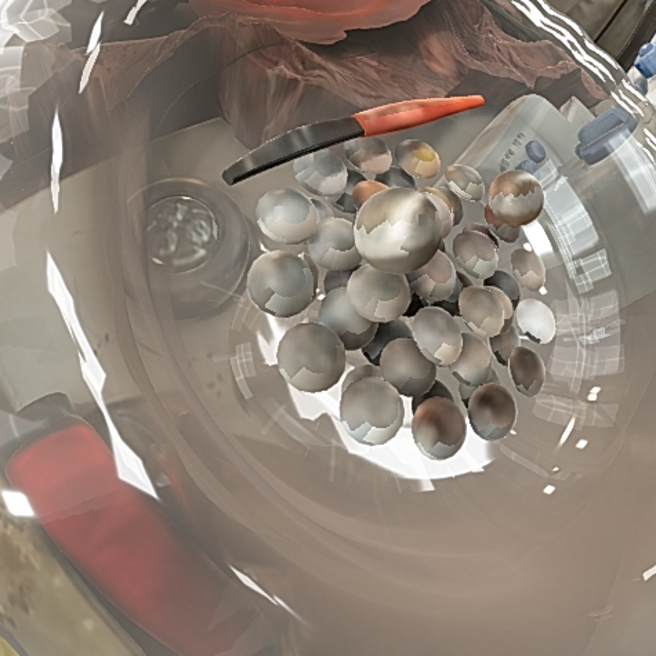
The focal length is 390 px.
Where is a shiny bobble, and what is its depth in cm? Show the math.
Pixel: (402, 246)
Opposite edges: (366, 262), (429, 199)
Apparent span = sqrt((429 - 366)^2 + (262 - 199)^2) = 89 px
True span: about 1.9 cm
Depth = focal length * true span / apparent span = 390 * 1.9 / 89 = 8.3 cm
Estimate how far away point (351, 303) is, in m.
0.100
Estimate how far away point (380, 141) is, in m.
0.119
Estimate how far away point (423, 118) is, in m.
0.112
